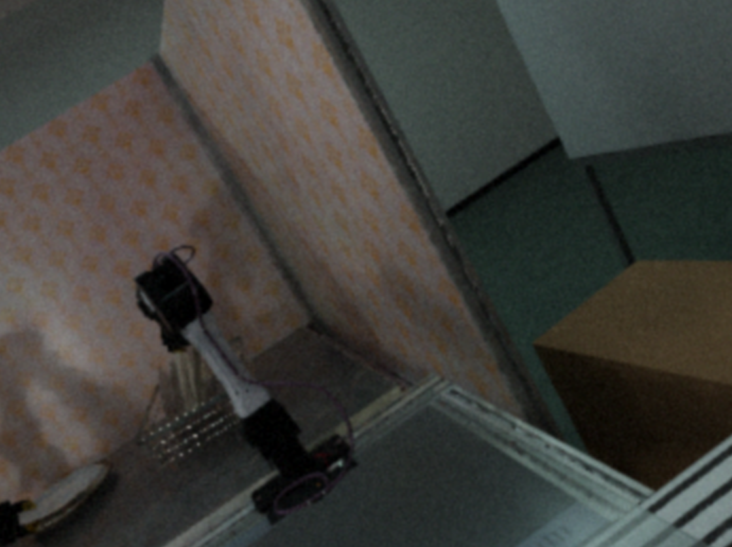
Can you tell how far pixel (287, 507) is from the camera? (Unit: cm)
93 cm.
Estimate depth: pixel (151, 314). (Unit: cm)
117 cm.
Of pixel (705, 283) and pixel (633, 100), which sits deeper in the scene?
Pixel (633, 100).
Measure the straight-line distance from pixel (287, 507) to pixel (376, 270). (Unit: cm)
45 cm.
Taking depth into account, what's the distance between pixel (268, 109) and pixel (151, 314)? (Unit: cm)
51 cm.
